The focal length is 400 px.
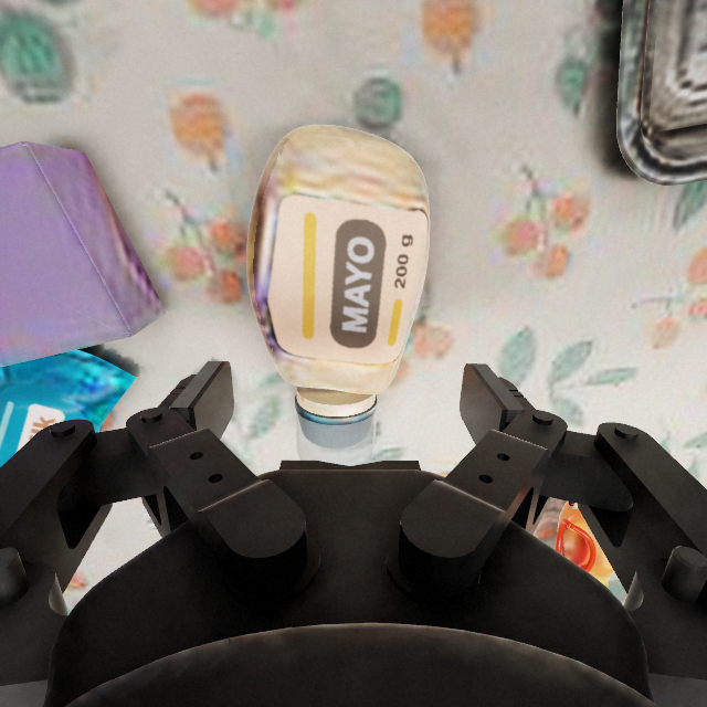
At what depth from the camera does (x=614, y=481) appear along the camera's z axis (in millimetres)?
99

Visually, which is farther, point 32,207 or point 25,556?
point 32,207

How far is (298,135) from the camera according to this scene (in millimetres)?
158

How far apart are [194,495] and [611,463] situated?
0.091 meters

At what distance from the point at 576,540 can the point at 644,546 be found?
0.173m

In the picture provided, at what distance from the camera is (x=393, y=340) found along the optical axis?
0.606ft

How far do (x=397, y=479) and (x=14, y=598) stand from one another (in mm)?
67

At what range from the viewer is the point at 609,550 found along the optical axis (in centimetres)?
9.4

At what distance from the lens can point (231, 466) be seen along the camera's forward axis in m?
0.077

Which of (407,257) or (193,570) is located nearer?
(193,570)

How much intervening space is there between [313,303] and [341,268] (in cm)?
1.9

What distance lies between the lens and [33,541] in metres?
0.075

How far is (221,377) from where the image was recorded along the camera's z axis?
0.445 ft

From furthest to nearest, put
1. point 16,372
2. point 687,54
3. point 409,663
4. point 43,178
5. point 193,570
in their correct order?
point 16,372 → point 687,54 → point 43,178 → point 193,570 → point 409,663

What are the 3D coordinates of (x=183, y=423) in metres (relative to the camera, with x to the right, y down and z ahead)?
(-0.042, 0.018, 0.101)

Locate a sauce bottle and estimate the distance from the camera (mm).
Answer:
[345, 335], 180 mm

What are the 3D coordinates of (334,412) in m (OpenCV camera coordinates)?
(-0.009, 0.028, 0.190)

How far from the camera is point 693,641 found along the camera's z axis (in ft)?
0.198
